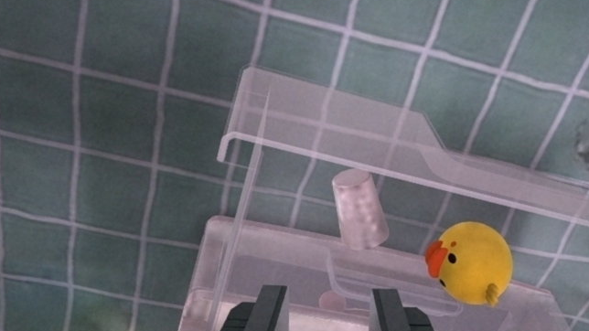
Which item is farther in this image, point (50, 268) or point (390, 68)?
point (50, 268)

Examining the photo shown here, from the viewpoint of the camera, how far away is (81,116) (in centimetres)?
29.2

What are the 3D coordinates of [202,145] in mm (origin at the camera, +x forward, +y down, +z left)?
(299, -10, 47)

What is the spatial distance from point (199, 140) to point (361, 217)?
4.42 inches

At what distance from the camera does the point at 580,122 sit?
291mm

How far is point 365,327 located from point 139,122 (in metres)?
0.150

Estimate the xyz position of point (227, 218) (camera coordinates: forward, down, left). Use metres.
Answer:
(0.322, 0.029, 0.037)

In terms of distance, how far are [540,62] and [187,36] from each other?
0.170 m

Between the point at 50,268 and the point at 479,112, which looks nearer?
the point at 479,112

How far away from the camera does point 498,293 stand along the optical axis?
0.219 metres

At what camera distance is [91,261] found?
0.341 meters

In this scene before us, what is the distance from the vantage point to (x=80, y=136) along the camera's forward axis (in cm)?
30.1

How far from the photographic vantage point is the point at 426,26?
27.0 centimetres

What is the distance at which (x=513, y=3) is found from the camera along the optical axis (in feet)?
0.861

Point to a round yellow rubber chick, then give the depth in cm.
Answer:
(474,265), 21.5 cm

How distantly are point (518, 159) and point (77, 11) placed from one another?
0.230m

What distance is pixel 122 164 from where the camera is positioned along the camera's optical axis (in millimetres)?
310

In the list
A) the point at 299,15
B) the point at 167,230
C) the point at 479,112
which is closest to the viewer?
the point at 299,15
